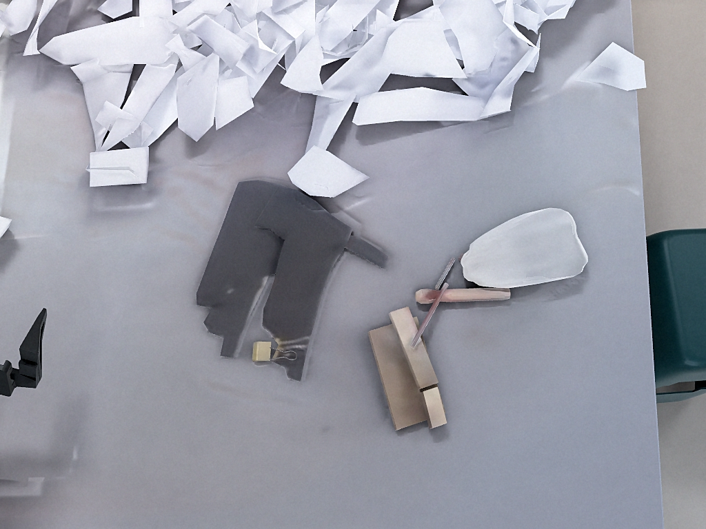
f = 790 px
depth reading for the bent paper strip at (130, 171) (millimetres) = 1089
the dark grey cutout at (243, 275) depth from viewpoint (millimetres) = 1125
the brown strips at (400, 412) depth estimate (millimetres) = 1102
the brown strips at (400, 412) to the bent paper strip at (130, 171) straight line (millimetres) = 505
